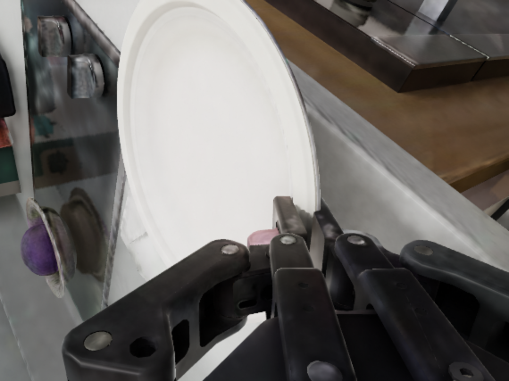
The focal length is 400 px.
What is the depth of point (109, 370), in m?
0.078
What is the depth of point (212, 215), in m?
0.241
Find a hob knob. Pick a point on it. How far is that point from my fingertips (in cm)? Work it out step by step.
Where the fingertips would meet: at (295, 217), depth ≈ 17.0 cm
Hob knob: at (55, 28), depth ≈ 40.3 cm
Ahead = object depth − fingertip depth = 40.3 − 17.0 = 23.3 cm
Right of the fingertips ≈ -19.8 cm
Down from the fingertips ≈ -18.8 cm
Total distance = √(ahead² + right² + down²) = √(23.3² + (-19.8)² + (-18.8)²) = 35.9 cm
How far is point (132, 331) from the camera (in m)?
0.086
